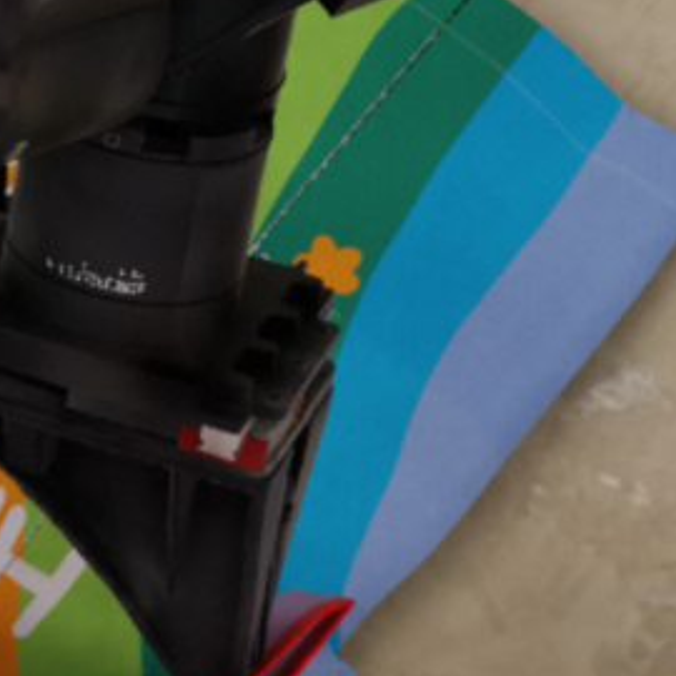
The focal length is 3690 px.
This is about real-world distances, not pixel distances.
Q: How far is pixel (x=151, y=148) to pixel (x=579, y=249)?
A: Best guess: 28.2 centimeters.
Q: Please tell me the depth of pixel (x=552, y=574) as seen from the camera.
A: Close to 108.1 centimeters.
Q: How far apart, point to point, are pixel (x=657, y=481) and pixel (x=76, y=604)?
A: That's roughly 17.6 centimeters.
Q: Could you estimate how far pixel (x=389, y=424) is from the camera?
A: Its depth is about 106.3 centimeters.
